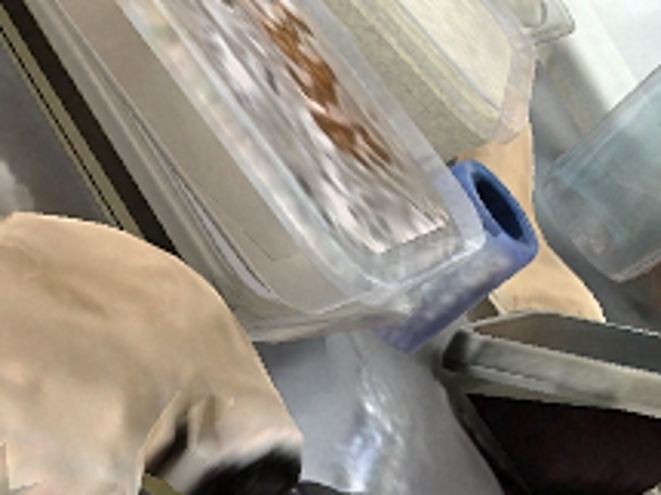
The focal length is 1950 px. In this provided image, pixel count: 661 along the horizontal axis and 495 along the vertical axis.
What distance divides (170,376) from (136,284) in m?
0.025

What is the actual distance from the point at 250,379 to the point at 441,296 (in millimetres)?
188

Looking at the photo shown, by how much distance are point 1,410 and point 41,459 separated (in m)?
0.013

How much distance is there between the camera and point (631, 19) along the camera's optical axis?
96.4cm

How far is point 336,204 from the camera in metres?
0.507

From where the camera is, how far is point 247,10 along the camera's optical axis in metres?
0.543

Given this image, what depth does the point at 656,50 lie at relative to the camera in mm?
954

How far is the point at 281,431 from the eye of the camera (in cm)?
44.7

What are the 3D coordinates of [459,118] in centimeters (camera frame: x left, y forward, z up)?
(-4.4, 66.9, 4.4)

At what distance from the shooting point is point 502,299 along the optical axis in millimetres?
706

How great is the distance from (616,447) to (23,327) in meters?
0.277

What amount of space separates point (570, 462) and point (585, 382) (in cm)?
3.7

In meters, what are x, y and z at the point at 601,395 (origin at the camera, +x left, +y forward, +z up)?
(-0.087, 0.622, -0.048)

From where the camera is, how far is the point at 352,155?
536 mm

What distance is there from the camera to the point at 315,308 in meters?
0.509

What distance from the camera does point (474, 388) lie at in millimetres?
672

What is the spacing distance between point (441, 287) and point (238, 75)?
145 millimetres

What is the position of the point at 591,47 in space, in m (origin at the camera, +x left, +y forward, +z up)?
(-0.132, 0.978, 0.101)
